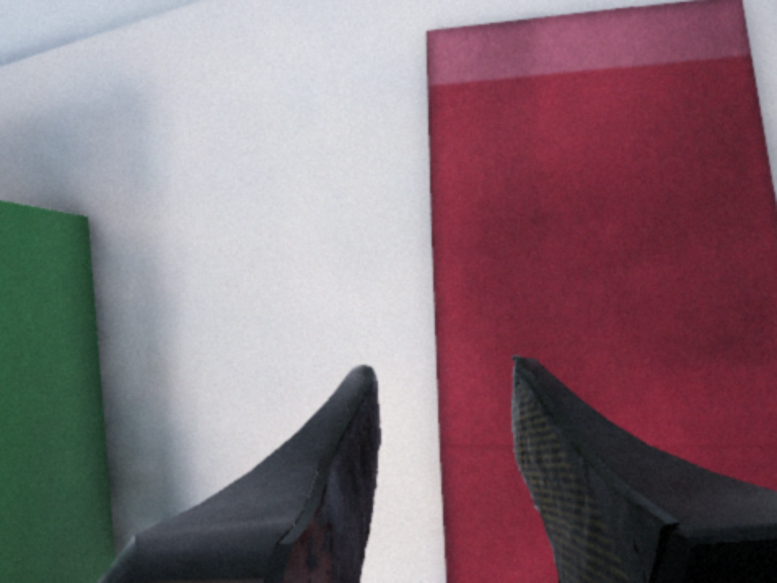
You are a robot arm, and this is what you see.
1. sideways and vertical correction to aim the gripper at point (528, 220) in millimetres?
right 32 and up 31
2. What lateral correction lines the TCP up with point (39, 525) in millimetres?
left 144
3. Point (142, 111) closer than 140mm to the fingertips? Return a boolean.
false
